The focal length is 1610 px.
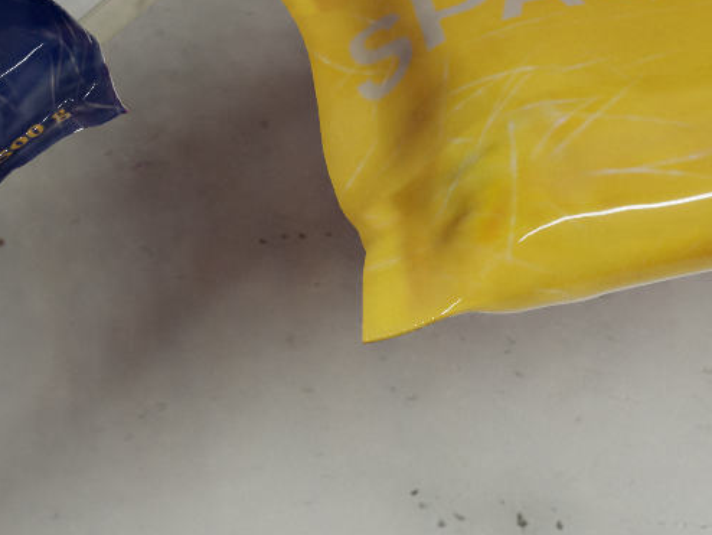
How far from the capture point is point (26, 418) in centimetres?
41.9

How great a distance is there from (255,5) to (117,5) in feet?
0.301

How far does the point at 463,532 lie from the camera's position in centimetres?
40.9

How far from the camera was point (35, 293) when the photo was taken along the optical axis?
0.441 meters

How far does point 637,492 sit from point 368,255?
0.494ft

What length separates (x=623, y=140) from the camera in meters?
0.298

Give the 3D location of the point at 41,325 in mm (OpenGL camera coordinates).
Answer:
(-86, -16, -435)

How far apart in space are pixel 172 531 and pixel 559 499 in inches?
3.93

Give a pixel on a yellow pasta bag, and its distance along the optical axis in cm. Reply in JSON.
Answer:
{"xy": [535, 72], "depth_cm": 30.3}

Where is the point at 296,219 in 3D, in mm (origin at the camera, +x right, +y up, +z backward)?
(-17, 14, -461)

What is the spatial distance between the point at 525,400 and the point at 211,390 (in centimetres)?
8.4

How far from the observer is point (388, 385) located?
1.417ft

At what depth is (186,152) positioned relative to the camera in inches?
18.62

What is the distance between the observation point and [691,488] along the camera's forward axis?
420 mm

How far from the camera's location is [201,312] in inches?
17.38
